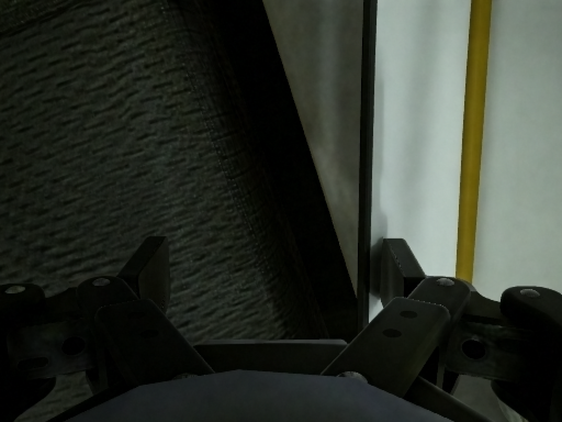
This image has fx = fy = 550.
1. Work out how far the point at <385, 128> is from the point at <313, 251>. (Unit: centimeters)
Close to 71 centimeters.
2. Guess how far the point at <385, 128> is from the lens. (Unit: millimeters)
I'd say 171 millimeters.
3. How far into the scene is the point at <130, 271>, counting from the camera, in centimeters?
Approximately 14 centimeters.
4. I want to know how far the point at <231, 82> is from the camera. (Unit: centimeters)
55 centimeters from the camera.
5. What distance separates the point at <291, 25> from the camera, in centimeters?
I'd say 38 centimeters.
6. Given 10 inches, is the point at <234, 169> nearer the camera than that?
no
